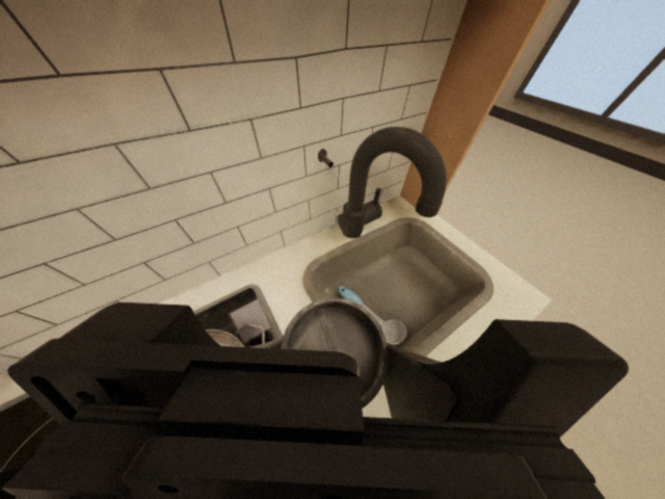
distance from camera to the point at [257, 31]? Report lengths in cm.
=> approx. 14.8 cm
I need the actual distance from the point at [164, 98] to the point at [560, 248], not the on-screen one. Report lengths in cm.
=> approx. 184.5 cm
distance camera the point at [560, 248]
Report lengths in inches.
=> approx. 48.7 in
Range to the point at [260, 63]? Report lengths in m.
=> approx. 0.161 m
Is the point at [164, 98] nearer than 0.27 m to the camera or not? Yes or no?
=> yes
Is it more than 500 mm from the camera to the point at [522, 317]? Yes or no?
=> no
